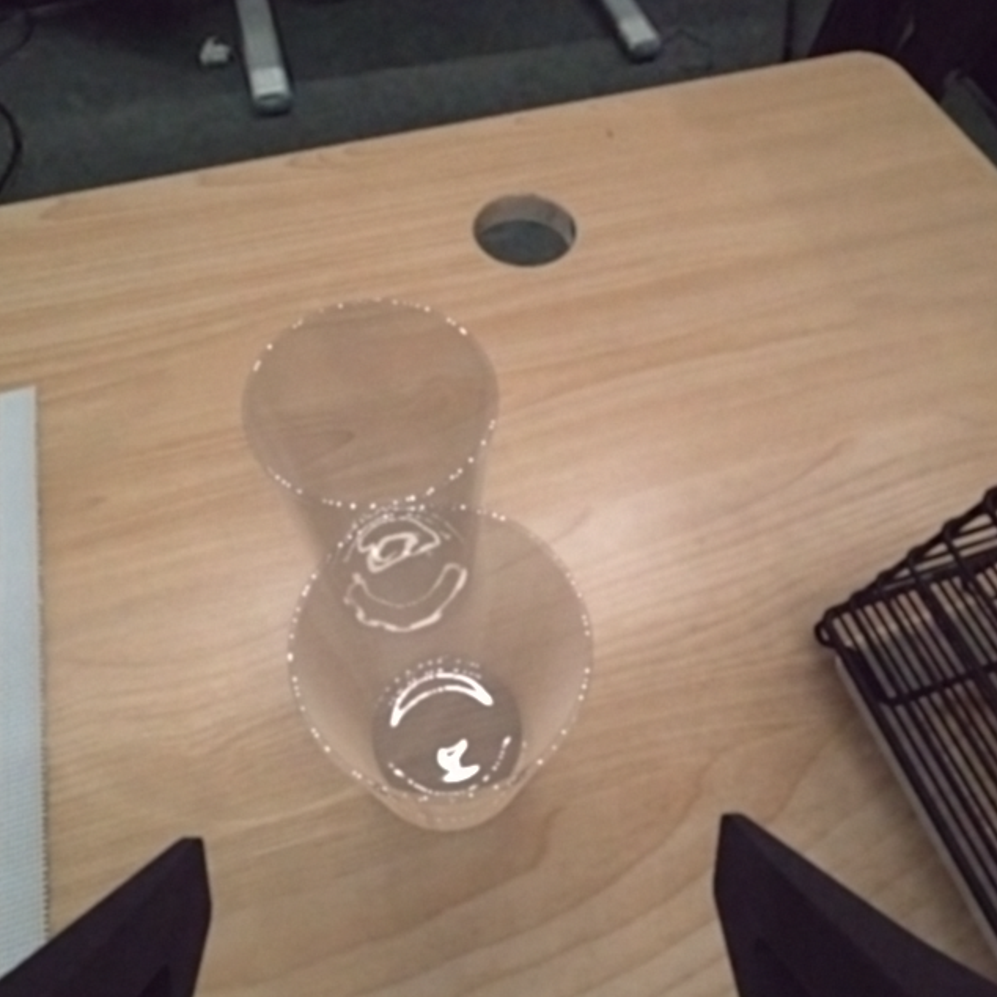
I'm wondering whether the clear glass near (453, 719) is less wide than 0.05 m. Format: JSON
=> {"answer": false}
